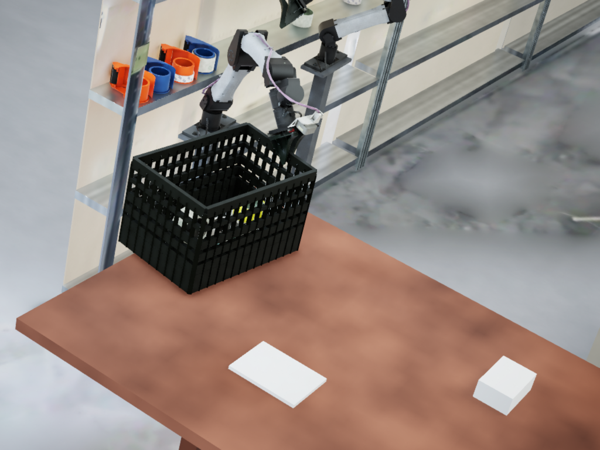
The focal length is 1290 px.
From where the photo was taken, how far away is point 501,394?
128.83 inches

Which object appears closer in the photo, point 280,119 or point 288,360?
point 288,360

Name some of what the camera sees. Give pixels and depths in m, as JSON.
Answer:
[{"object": "orange tape dispenser", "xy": [183, 66], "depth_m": 4.340}, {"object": "black plastic crate", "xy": [265, 243], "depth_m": 3.579}]

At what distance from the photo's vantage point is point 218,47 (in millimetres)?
4678

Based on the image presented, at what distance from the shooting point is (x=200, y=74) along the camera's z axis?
4455mm

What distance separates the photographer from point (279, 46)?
188.84 inches

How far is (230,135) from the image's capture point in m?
3.699

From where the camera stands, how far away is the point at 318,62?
4.696 m

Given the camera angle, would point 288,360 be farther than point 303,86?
No

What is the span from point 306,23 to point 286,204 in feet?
5.246

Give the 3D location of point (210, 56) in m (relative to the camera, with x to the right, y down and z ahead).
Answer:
(-0.310, -0.581, 4.445)

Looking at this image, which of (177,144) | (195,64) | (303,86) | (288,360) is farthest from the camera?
(303,86)

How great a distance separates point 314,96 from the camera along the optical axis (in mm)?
4820

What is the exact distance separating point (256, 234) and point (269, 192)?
134 mm

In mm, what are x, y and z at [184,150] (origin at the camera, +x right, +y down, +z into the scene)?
(-321, -207, 3574)

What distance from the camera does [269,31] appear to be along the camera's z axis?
192.73 inches

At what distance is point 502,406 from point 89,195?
174.2 cm

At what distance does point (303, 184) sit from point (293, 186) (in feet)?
0.190
